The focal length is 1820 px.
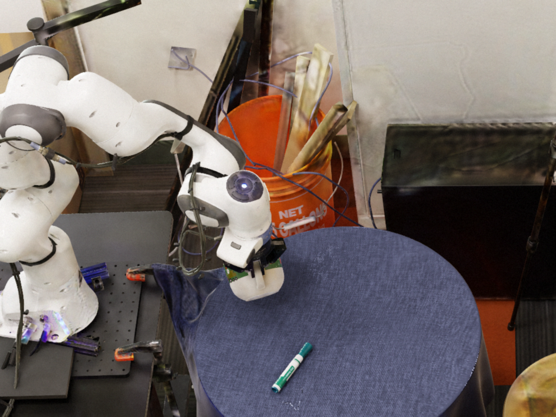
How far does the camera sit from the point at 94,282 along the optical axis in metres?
3.936

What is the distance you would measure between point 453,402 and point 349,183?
1499 mm

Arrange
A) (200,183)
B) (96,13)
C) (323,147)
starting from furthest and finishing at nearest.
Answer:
(323,147) → (96,13) → (200,183)

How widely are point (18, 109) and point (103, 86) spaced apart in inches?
6.47

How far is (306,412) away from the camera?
3.720m

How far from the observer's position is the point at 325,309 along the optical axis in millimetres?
3893

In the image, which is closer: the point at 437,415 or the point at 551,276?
the point at 437,415

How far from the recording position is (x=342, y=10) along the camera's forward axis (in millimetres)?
4370

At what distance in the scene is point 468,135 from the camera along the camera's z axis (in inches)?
179.18

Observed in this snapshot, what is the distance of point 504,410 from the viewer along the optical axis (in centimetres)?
382.9

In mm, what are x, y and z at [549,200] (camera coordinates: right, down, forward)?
(664, -19, 4452)

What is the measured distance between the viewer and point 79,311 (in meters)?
3.822

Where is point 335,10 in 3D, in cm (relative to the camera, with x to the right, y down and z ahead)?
(13.7, -47.5, 437.1)

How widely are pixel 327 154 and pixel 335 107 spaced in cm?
27.9

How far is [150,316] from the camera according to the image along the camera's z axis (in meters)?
3.883

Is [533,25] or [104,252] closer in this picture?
[104,252]

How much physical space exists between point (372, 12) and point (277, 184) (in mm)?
578
